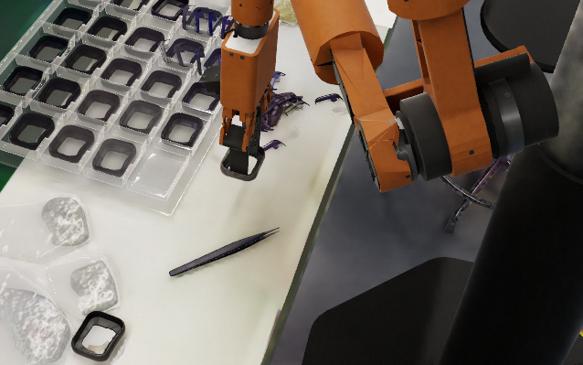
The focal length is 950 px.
1. Find the distance between point [177, 293] and the camera.
About 107.4 cm.
2. How far from point [379, 114] is point [344, 53]?
About 7.6 cm.
3. Can you estimate how far point [391, 266] is from point [433, 121]?
The distance is about 146.0 cm.
4. Point [379, 114] — depth?
It's 70.1 cm away.
5. point [391, 266] or point [433, 121] nearer to camera
Point [433, 121] sits closer.
6. Depth check: which is nearer the camera, point [332, 284] or point [517, 286]?
Pretty sure it's point [517, 286].
7. Where along the depth axis is point [344, 53], counting from the camera?
About 75.1 cm from the camera.
8. Roughly how far is point [177, 293] from point [332, 284] in the actual scene?
It's about 102.3 cm.
